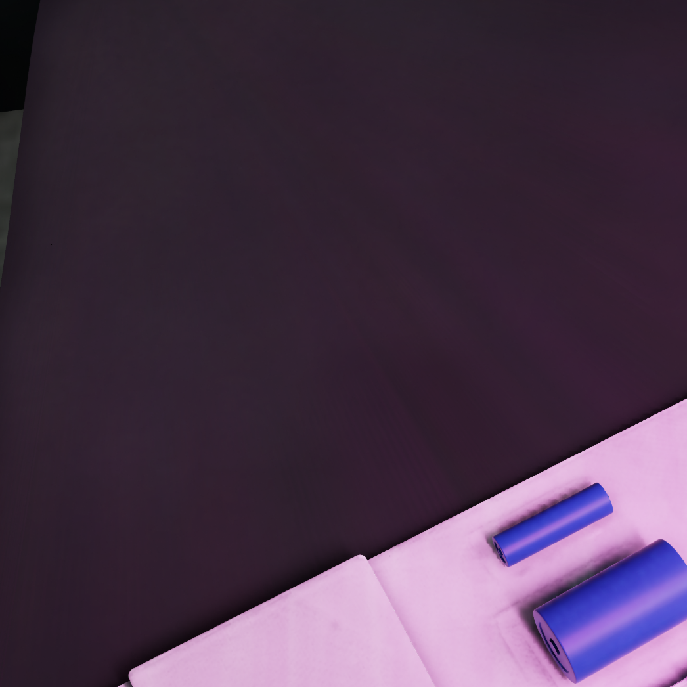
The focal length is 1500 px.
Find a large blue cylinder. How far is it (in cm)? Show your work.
Position in the image: (662, 588)
Endpoints: (597, 573), (640, 646)
Apparent size = sqrt((640 - 597)**2 + (646 - 573)**2) = 85 px
Real size ~ 3.2 cm
Distance from the camera = focal length * real size / apparent size = 1500 * 3.2 / 85 = 56.5 cm
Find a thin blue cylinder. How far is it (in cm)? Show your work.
Position in the image: (543, 535)
Endpoints: (497, 553), (608, 495)
Apparent size = sqrt((608 - 497)**2 + (553 - 495)**2) = 125 px
Real size ~ 5.1 cm
Distance from the camera = focal length * real size / apparent size = 1500 * 5.1 / 125 = 61.2 cm
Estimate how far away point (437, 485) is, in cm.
64.3
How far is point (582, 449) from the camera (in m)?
0.64
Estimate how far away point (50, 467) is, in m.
0.67
